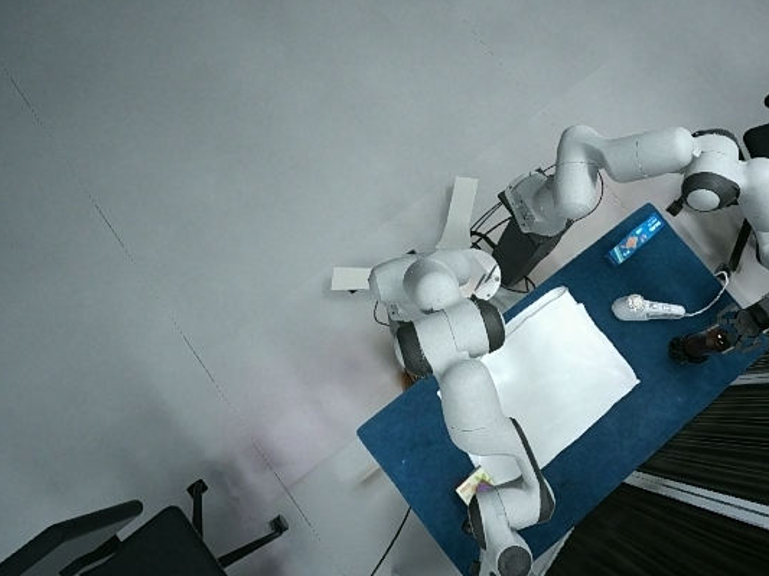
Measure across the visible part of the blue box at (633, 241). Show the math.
Actual size ≈ 21.9 cm
Opposite edges: (610, 261), (660, 218)
Apparent size = √((660 - 610)² + (261 - 218)²) = 66 px
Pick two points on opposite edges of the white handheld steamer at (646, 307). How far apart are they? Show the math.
Actual size ≈ 20.7 cm
Opposite edges: (611, 307), (683, 307)
Apparent size = 683 - 611 = 72 px
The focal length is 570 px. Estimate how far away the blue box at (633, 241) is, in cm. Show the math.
Depth = focal length · actual size / apparent size = 570 · 21.9 / 66 = 189.1 cm
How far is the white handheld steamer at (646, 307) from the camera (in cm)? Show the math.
Depth = focal length · actual size / apparent size = 570 · 20.7 / 72 = 163.9 cm
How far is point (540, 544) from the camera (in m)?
1.604
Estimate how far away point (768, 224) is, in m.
1.311
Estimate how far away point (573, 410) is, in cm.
169.3
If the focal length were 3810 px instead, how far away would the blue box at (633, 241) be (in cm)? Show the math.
Depth = focal length · actual size / apparent size = 3810 · 21.9 / 66 = 1264.2 cm
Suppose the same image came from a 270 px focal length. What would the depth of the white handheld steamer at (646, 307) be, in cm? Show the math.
Depth = focal length · actual size / apparent size = 270 · 20.7 / 72 = 77.6 cm
